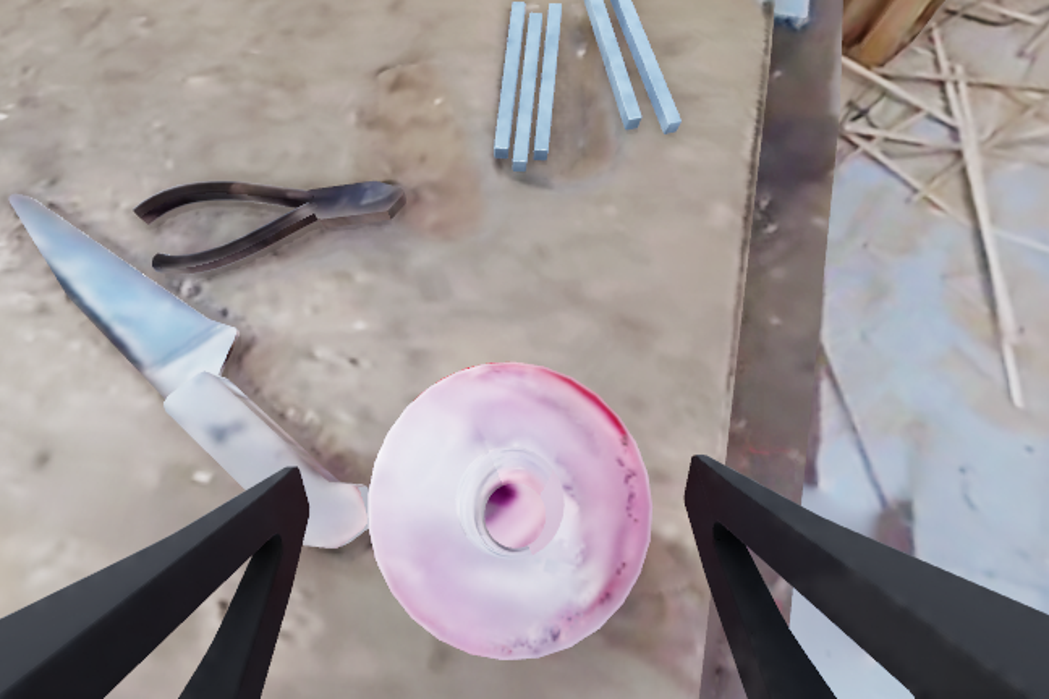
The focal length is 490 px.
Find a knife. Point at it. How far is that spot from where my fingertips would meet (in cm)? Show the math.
Where the fingertips would meet: at (495, 481), depth ~ 11.4 cm
Knife: at (109, 282), depth ~ 27.6 cm
Ahead = object depth - fingertip depth = 27.6 - 11.4 = 16.2 cm
Right of the fingertips ~ -21.8 cm
Down from the fingertips ~ -6.9 cm
Straight-line distance = sqrt(ahead**2 + right**2 + down**2) = sqrt(16.2**2 + (-21.8)**2 + (-6.9)**2) = 28.0 cm
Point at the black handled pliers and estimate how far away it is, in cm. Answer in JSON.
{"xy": [305, 204], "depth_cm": 28.4}
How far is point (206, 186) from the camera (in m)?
0.286
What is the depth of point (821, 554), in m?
0.068
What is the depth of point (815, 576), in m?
0.070
